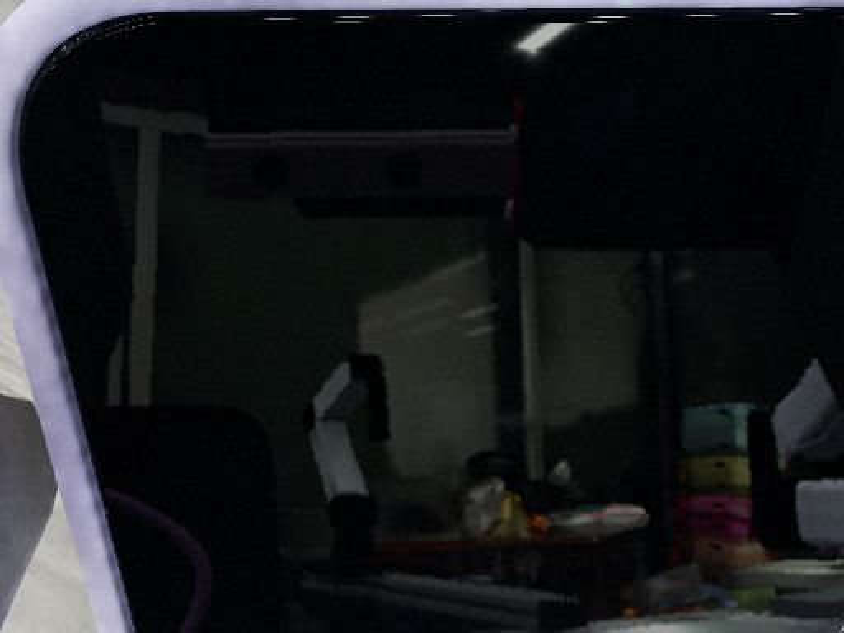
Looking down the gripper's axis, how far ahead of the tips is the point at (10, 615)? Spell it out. Seven centimetres
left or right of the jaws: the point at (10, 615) Left
